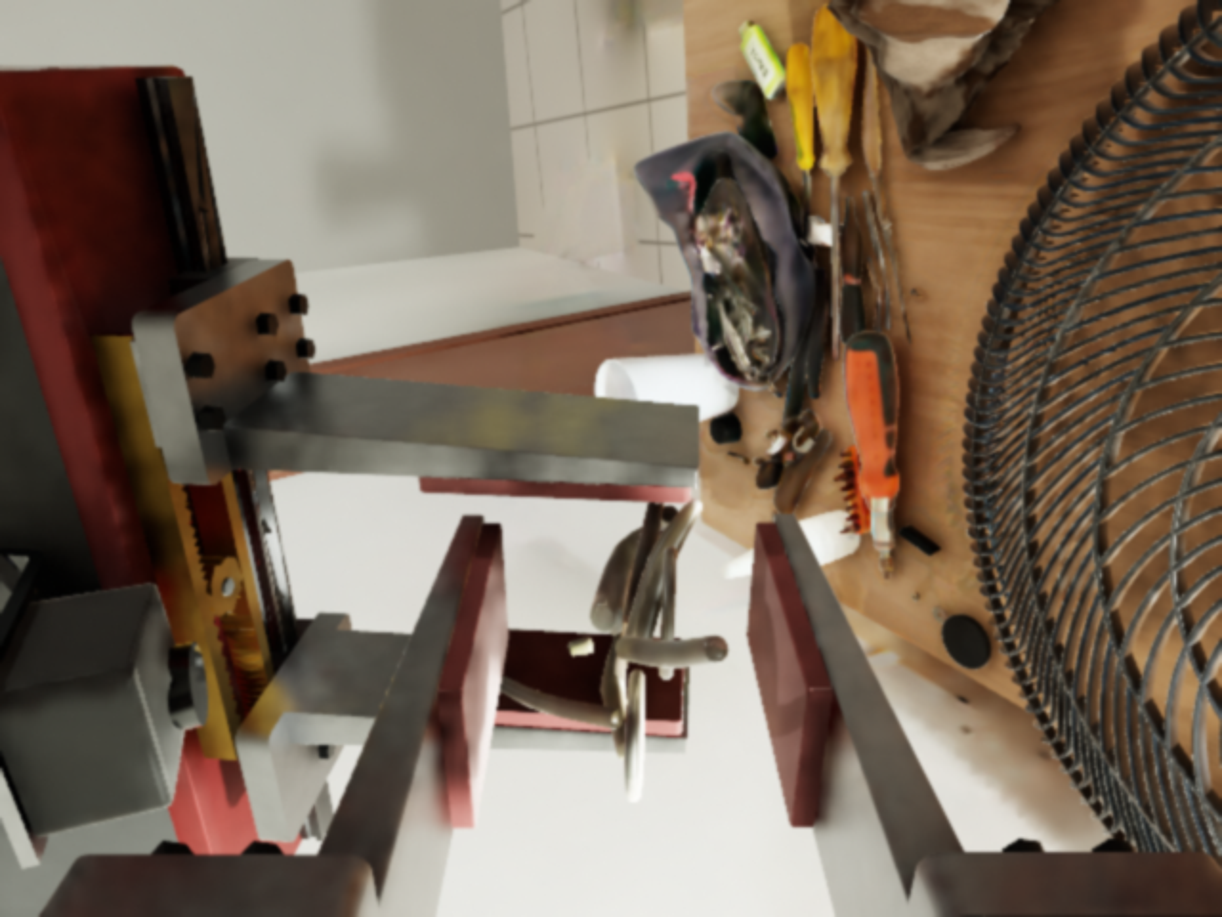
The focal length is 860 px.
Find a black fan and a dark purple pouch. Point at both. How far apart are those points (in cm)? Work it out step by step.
Black fan: at (1135, 780), depth ~ 41.6 cm
Dark purple pouch: at (671, 184), depth ~ 75.8 cm
Gap in the image plane ~ 44.3 cm
Depth gap = 75.8 - 41.6 = 34.2 cm
Total distance = sqrt(gap in the image plane**2 + depth gap**2) = sqrt(44.3**2 + 34.2**2) = 56.0 cm
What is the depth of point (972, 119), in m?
0.519
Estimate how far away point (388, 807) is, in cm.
8.7
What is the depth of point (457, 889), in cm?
53.2
